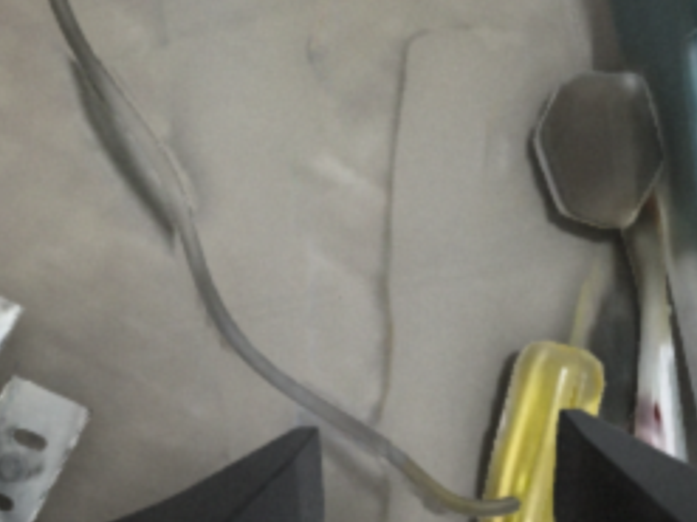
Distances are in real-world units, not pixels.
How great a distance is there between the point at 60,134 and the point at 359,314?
7.1 cm

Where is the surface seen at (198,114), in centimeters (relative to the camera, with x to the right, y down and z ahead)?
(-3.1, -3.1, 19.1)

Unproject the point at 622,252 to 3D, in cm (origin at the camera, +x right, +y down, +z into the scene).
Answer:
(6.5, -0.2, 20.4)

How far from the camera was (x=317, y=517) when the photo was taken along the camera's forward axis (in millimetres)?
105

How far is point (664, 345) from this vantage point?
195mm

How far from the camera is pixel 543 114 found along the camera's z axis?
0.667 ft

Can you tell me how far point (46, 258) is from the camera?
184mm

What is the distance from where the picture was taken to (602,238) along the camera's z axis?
20.3 centimetres

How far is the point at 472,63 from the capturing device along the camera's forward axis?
0.201 metres

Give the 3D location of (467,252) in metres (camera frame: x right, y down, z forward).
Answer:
(0.027, -0.002, 0.198)

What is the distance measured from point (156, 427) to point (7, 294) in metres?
0.039

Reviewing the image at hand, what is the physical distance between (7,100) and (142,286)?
45 mm

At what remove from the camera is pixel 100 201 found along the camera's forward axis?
18.6 centimetres

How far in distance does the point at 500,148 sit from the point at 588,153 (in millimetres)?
21

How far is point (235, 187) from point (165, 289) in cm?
2.6

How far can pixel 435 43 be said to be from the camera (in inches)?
7.89

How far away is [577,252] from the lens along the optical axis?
0.663 ft

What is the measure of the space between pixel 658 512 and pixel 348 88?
0.150 metres
